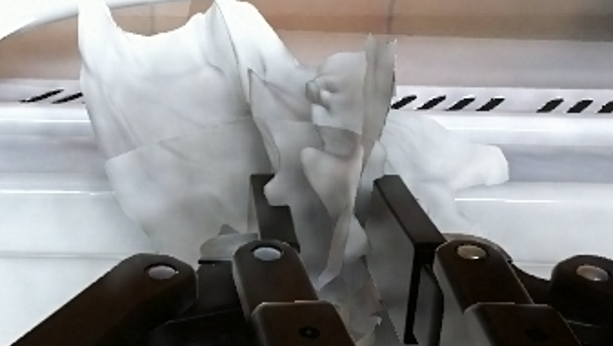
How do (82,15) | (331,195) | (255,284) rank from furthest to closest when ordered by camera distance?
(82,15) > (331,195) > (255,284)

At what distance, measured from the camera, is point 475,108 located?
0.26m

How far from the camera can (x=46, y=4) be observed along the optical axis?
0.22m

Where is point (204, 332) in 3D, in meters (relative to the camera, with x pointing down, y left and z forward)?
(0.026, 0.017, 0.117)

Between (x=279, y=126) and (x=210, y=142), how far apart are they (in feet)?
0.08

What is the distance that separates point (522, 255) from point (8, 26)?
16.5 cm

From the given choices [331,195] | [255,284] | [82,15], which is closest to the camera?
[255,284]

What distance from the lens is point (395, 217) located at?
0.15 meters

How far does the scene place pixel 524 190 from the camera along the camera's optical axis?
188 mm

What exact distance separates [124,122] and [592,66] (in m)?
0.23

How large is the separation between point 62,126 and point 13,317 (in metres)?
0.06

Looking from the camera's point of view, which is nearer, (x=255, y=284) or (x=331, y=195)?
(x=255, y=284)

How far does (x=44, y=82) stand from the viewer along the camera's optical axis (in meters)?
0.25

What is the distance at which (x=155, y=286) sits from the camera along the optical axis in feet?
0.36

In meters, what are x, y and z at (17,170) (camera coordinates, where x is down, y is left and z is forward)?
(-0.001, 0.073, 0.176)

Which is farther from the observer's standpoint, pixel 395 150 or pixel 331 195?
pixel 395 150

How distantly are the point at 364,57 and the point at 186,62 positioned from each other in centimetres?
4.2

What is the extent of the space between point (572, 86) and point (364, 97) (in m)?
0.17

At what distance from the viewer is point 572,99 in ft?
0.90

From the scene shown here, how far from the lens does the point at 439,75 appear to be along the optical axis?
29.1 cm

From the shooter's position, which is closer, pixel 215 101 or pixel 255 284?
pixel 255 284

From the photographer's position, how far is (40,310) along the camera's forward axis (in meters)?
0.19

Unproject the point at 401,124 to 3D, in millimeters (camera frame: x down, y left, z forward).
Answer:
(-12, -23, 181)
